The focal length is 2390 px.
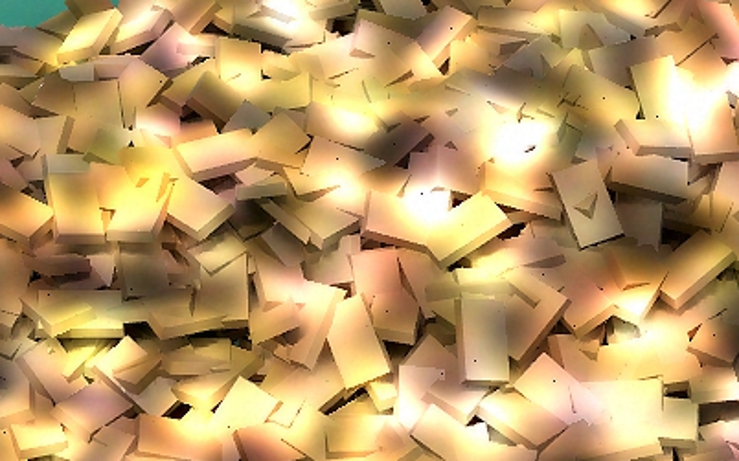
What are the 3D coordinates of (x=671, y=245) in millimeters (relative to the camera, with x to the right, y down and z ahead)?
(39, 2, 311)

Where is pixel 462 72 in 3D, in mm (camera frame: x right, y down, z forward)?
(12, -21, 320)

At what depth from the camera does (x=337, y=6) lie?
334 mm

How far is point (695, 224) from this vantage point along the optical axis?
30.8cm

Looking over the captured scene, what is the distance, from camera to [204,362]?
0.966 feet

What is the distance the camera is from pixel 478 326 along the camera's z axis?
0.970 feet

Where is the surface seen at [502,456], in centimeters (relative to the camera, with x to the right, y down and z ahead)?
(1.6, 2.7, 28.8)

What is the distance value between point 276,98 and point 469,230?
1.43 inches

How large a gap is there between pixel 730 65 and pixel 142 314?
0.293ft

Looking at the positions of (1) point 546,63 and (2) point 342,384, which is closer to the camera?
(2) point 342,384

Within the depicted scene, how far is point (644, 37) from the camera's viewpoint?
1.062 ft

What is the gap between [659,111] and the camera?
1.043ft

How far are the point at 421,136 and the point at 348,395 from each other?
0.037m

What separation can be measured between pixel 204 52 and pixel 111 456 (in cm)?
6.9

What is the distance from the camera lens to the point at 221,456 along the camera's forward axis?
0.288 metres

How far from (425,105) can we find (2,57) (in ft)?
0.205

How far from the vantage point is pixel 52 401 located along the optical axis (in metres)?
0.292

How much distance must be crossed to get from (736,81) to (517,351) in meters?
0.054

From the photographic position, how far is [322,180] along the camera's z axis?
1.003ft
